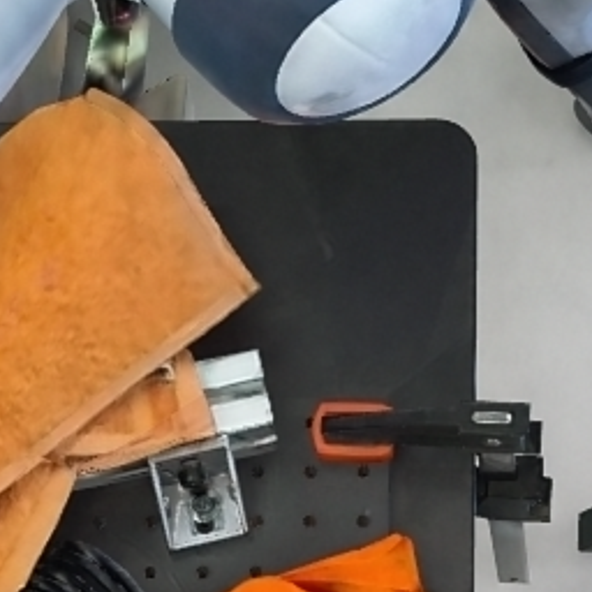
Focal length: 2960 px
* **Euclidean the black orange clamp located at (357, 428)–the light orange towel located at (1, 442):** 0.6 feet
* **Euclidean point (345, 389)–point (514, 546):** 0.5 feet
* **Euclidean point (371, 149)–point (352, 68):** 1.8 feet
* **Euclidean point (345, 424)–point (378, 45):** 1.6 feet
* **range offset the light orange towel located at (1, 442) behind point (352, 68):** 1.4 feet
